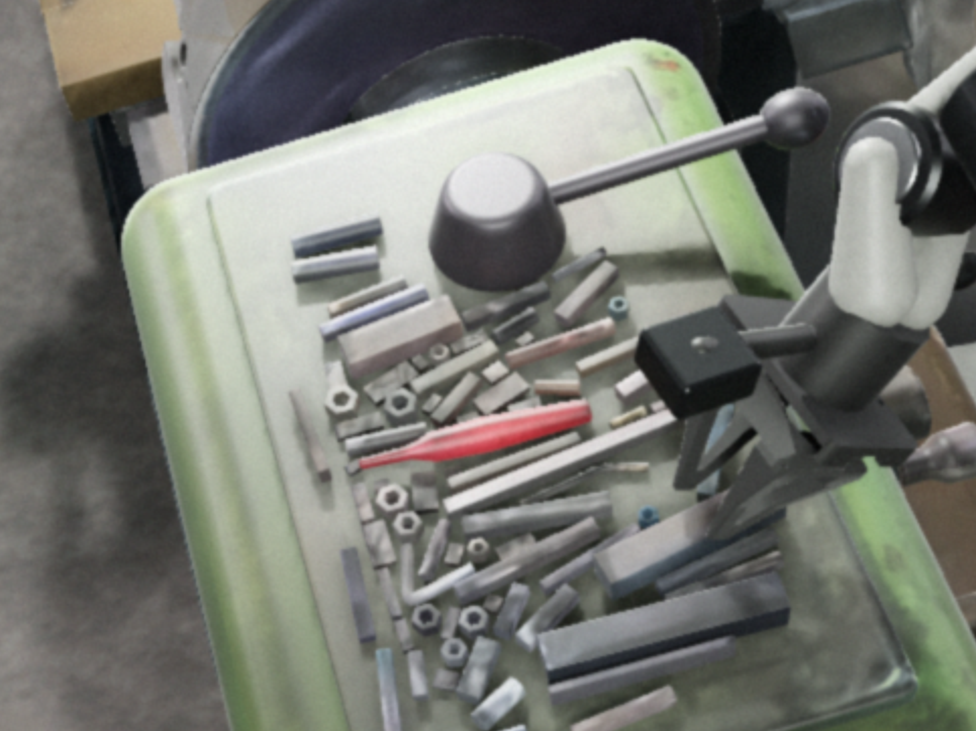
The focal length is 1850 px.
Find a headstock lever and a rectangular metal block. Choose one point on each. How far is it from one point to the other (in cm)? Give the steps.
Headstock lever: pixel (510, 217), depth ≈ 103.3 cm
Rectangular metal block: pixel (431, 318), depth ≈ 104.6 cm
Gap across the image ≈ 7.0 cm
Depth gap = 104.6 - 103.3 = 1.3 cm
Distance = √(gap across the image² + depth gap²) = √(7.0² + 1.3²) = 7.1 cm
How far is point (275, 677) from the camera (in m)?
0.983
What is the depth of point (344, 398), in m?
1.044
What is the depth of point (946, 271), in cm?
84.2
